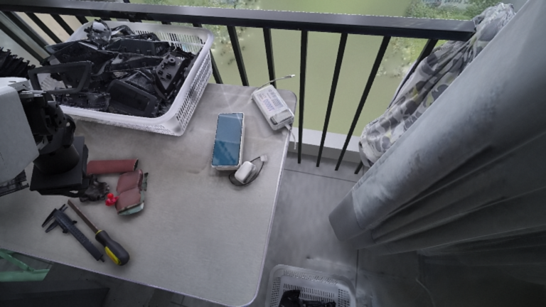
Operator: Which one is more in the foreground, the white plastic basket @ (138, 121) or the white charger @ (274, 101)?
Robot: The white plastic basket.
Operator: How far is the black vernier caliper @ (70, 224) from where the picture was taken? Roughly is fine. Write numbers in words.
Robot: Fifty-nine centimetres.
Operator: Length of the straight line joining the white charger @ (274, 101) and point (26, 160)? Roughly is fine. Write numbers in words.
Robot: Fifty-four centimetres.
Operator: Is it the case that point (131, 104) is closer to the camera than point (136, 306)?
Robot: Yes.
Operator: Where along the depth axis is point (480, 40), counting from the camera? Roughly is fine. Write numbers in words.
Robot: Fifty-two centimetres.
